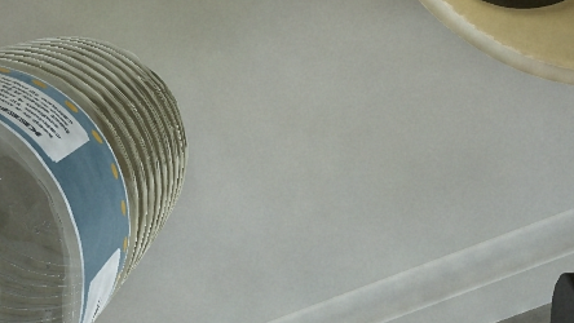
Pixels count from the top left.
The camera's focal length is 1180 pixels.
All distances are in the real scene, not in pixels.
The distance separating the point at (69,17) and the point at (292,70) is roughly six centimetres.
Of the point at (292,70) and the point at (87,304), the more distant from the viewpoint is the point at (292,70).
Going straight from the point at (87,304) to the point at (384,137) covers fifteen centimetres.
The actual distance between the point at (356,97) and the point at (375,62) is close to one centimetre.
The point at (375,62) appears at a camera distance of thirty-three centimetres.
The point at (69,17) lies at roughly thirty-three centimetres from the camera.
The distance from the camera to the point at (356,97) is thirty-three centimetres.
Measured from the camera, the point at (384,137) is thirty-three centimetres away.
